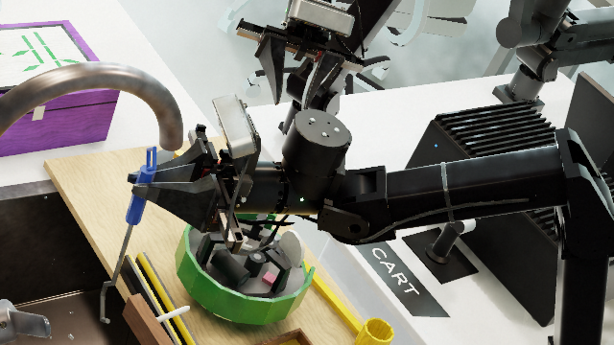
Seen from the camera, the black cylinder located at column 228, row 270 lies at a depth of 109.5 cm.
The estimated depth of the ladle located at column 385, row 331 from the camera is 116.7 cm.
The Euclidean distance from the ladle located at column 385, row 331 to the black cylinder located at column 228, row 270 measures 21.4 cm.
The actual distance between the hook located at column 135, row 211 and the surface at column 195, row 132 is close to 12.1 cm.
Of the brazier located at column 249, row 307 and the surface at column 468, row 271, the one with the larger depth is the surface at column 468, row 271.
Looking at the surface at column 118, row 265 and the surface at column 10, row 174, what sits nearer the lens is the surface at column 118, row 265.
